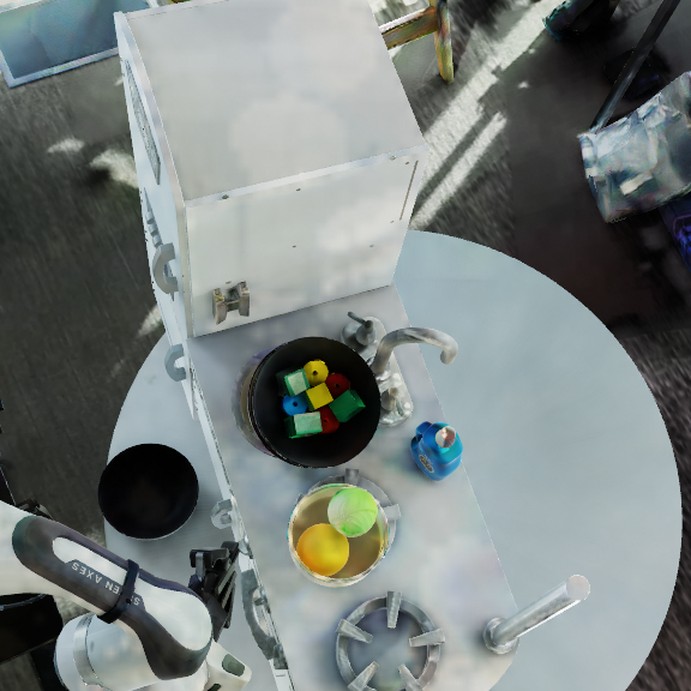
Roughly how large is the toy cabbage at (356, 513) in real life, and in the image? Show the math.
Actual span ≈ 6.1 cm
Edge pixels: (331, 498), (373, 524)
Apparent span = √((373 − 331)² + (524 − 498)²) = 49 px
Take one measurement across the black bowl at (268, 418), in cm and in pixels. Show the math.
Actual span ≈ 17.0 cm
Edge pixels: (269, 356), (363, 449)
Apparent span = √((363 − 269)² + (449 − 356)²) = 132 px
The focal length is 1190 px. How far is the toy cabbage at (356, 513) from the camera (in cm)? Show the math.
Depth = focal length × actual span / apparent span = 1190 × 6.1 / 49 = 148.1 cm
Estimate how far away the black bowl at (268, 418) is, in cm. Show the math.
Depth = focal length × actual span / apparent span = 1190 × 17.0 / 132 = 153.3 cm
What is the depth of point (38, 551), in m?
1.16
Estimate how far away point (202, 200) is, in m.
1.28
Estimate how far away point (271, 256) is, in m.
1.46
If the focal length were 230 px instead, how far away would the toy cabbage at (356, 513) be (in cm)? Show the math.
Depth = focal length × actual span / apparent span = 230 × 6.1 / 49 = 28.6 cm
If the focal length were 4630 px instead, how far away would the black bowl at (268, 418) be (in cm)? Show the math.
Depth = focal length × actual span / apparent span = 4630 × 17.0 / 132 = 596.3 cm
